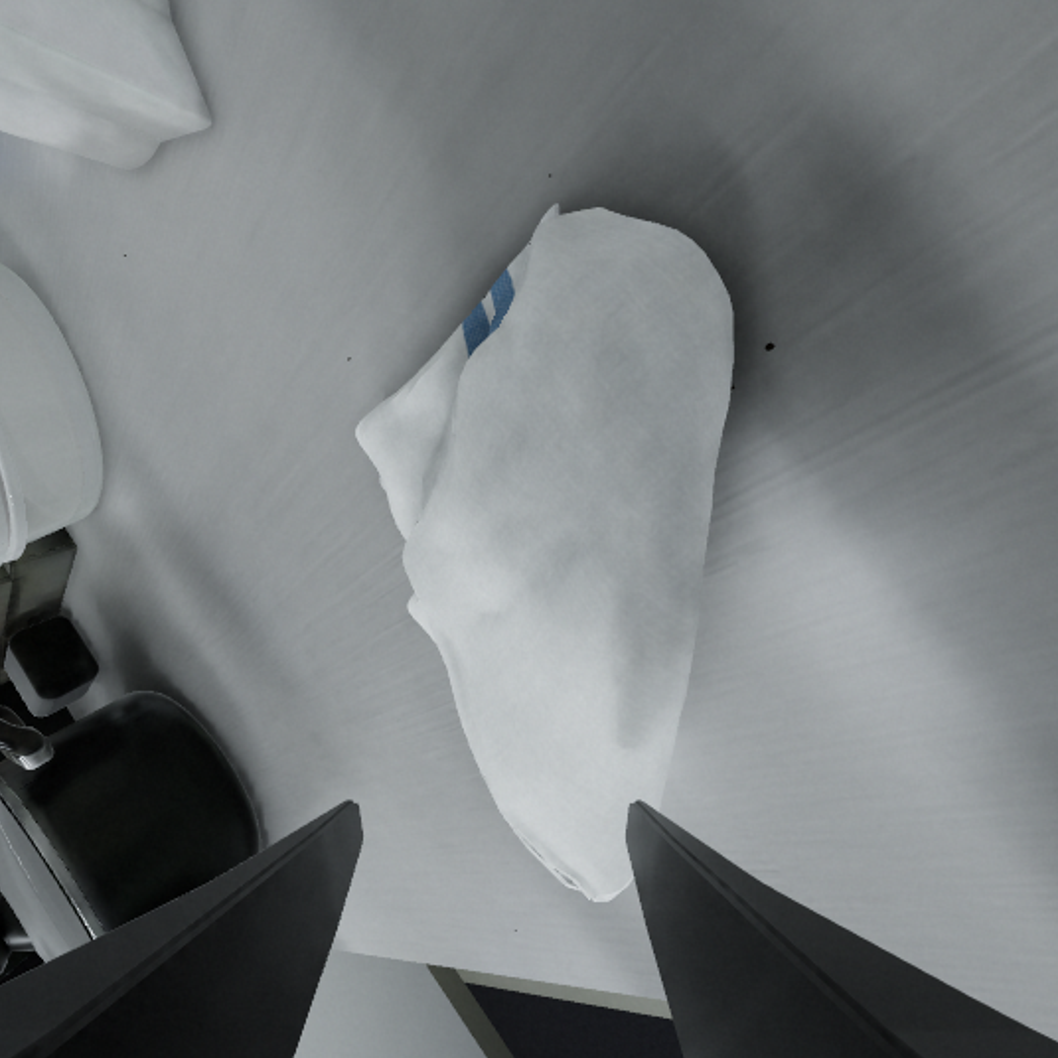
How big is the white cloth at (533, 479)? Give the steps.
True size ≈ 15.5 cm
Edges: (489, 790), (571, 213)
Size in the image = sqrt((571 - 489)^2 + (790 - 213)^2) = 583 px
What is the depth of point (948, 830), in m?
0.132
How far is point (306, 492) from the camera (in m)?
0.232
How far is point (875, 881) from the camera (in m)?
0.147
